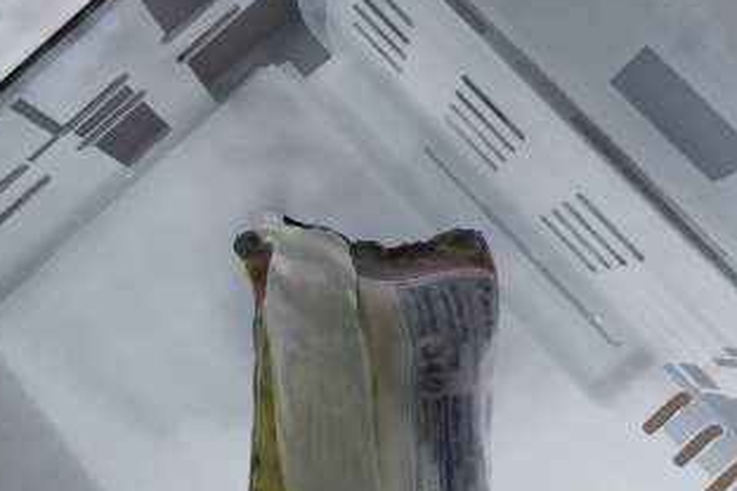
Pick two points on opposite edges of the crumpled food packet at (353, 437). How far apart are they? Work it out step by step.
True size ≈ 5.7 cm
Opposite edges: (250, 437), (491, 437)
Size in the image = 491 - 250 = 241 px
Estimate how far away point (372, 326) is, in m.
0.12
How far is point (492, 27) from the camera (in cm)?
15.1
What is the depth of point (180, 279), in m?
0.22
